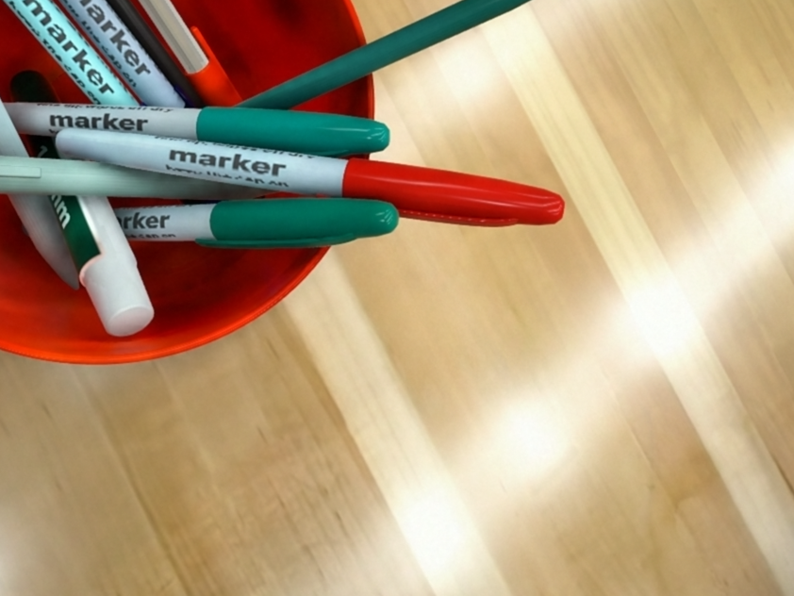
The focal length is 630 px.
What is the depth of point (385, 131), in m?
0.163
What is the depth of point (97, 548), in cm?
22.2
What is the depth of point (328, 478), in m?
0.240
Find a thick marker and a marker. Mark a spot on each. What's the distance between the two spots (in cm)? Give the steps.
Thick marker: at (105, 237), depth ≈ 17.5 cm
Marker: at (250, 170), depth ≈ 16.6 cm
Difference across the image ≈ 4.5 cm
Depth difference = 17.5 - 16.6 = 0.9 cm
Distance = √(difference across the image² + depth difference²) = √(4.5² + 0.9²) = 4.6 cm
